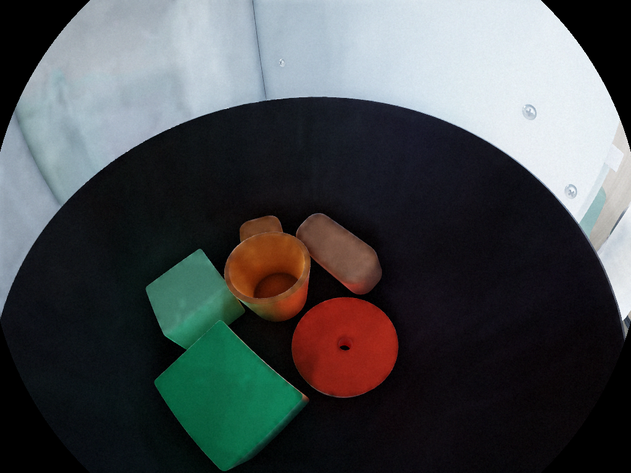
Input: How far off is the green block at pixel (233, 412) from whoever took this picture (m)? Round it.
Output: 0.04 m
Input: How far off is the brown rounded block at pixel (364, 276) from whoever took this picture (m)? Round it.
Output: 0.07 m
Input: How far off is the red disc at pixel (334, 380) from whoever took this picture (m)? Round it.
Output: 0.06 m
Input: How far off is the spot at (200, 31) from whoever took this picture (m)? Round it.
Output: 0.12 m
